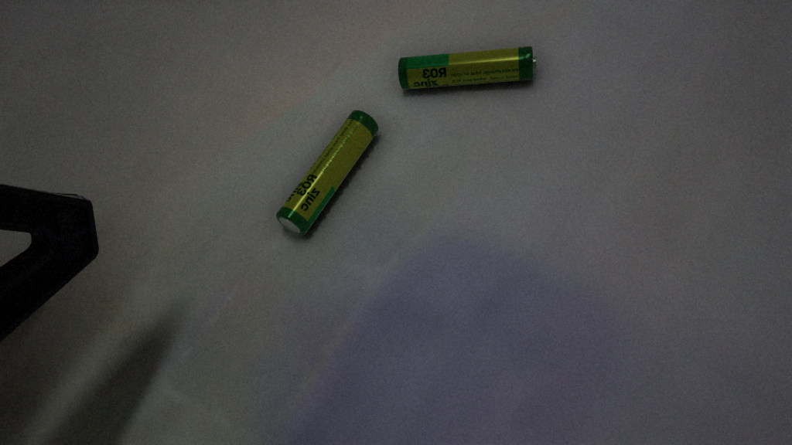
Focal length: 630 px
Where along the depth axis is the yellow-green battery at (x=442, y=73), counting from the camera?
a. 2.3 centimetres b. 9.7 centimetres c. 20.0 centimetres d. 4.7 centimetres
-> c
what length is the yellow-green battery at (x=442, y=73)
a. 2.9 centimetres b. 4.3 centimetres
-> b
